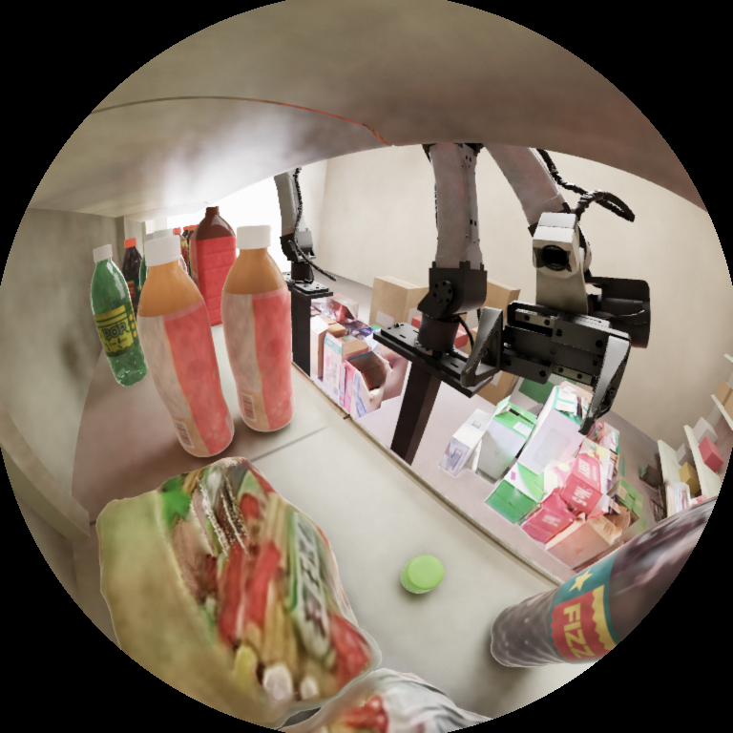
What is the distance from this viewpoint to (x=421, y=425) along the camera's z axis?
0.50 metres

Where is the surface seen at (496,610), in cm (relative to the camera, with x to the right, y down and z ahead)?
(10.2, 19.2, 11.9)

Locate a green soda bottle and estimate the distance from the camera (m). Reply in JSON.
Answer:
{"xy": [120, 346], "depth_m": 0.244}

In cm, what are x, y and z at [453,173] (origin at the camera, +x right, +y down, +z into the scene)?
(12.0, -26.5, 27.1)

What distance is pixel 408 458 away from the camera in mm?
554

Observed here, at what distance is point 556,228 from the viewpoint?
0.12 m

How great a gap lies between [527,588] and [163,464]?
0.36 metres

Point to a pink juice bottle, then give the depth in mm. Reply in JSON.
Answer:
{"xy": [247, 336], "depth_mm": 196}

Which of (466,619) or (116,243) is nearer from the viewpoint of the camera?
(466,619)

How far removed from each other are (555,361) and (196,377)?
30.3 cm

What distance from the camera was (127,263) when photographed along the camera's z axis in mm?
346

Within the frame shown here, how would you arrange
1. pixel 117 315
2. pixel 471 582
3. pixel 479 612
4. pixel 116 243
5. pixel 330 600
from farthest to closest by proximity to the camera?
pixel 116 243, pixel 117 315, pixel 471 582, pixel 479 612, pixel 330 600

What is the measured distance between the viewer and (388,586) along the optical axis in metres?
0.14

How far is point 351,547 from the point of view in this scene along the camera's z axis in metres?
0.17

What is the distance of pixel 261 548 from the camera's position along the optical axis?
11.3 cm

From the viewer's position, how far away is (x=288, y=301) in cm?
21.4

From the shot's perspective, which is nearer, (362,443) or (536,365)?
(536,365)

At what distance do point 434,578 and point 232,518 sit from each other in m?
0.14

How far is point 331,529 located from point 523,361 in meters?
0.22
